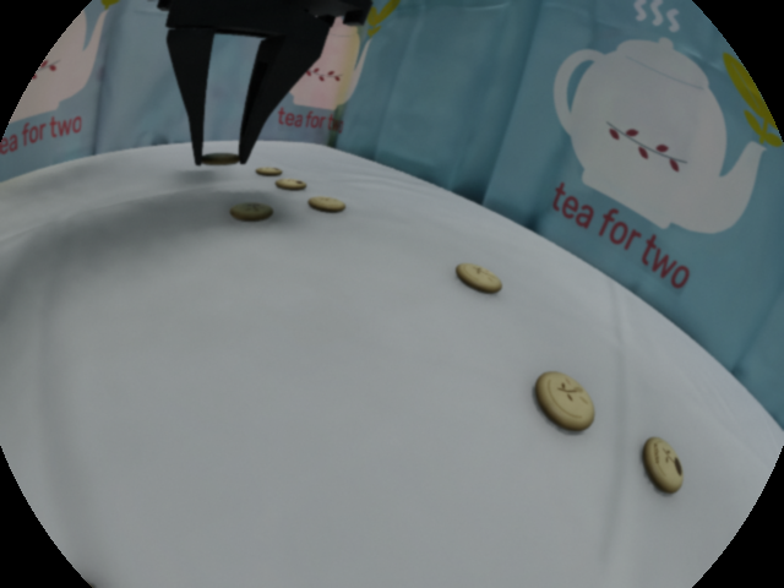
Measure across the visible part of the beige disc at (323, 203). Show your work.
Real span: about 2.4 cm
Opposite edges: (307, 201), (345, 207)
Span in pixels = sqrt((345 - 307)^2 + (207 - 201)^2) = 38 px
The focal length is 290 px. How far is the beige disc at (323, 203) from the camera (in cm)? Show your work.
Depth = focal length * real span / span in pixels = 290 * 2.4 / 38 = 18.3 cm
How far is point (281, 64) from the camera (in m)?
0.091
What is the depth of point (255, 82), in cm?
12.1
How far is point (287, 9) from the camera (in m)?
0.072
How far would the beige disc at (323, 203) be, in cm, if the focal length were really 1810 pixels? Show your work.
Depth = focal length * real span / span in pixels = 1810 * 2.4 / 38 = 114.3 cm
